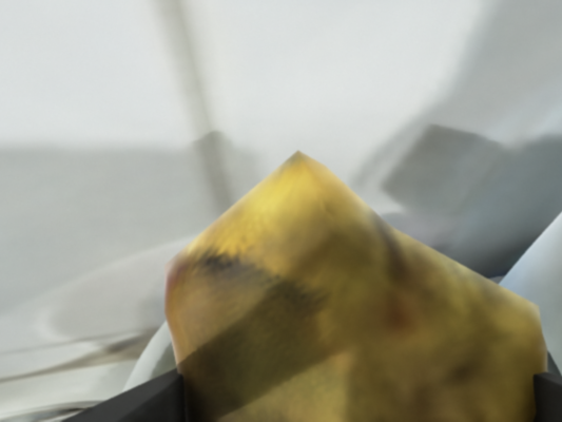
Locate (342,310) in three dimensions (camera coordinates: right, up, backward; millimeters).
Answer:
(9, -15, -65)

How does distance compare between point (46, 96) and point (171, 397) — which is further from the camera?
point (46, 96)

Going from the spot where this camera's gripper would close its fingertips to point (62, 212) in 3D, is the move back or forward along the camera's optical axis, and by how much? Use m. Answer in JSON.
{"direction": "forward", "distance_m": 0.040}

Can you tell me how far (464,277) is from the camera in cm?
7.2

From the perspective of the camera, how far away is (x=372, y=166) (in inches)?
4.77

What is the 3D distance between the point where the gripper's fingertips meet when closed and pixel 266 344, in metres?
0.024

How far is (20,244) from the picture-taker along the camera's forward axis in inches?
5.07

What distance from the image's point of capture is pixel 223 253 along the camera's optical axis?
65 mm

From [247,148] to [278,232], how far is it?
0.049m

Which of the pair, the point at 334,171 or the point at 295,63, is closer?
the point at 295,63

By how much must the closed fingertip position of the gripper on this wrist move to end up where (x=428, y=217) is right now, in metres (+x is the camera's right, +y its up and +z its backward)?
(0.040, 0.032, -0.074)

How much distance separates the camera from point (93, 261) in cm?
14.4

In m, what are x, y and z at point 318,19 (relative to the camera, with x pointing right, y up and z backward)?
(0.007, 0.035, -0.079)

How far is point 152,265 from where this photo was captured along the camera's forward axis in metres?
0.152

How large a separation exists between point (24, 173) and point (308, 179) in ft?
0.247

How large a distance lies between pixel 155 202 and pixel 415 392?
0.083 metres

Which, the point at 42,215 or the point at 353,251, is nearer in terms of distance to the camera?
the point at 353,251

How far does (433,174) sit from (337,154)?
0.115 feet

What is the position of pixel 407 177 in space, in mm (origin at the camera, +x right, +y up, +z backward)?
(38, 10, -129)

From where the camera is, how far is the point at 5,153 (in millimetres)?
97

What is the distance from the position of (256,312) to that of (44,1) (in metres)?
0.060

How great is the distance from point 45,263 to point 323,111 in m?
0.102

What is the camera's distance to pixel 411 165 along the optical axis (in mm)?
123

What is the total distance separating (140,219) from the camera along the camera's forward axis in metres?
0.127

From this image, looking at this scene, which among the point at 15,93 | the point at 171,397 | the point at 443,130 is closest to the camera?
the point at 171,397

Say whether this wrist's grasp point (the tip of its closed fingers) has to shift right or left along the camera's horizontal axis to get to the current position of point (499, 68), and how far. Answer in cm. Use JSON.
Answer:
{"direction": "right", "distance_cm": 3.7}

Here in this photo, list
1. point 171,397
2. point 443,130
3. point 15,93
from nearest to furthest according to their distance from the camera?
1. point 171,397
2. point 15,93
3. point 443,130
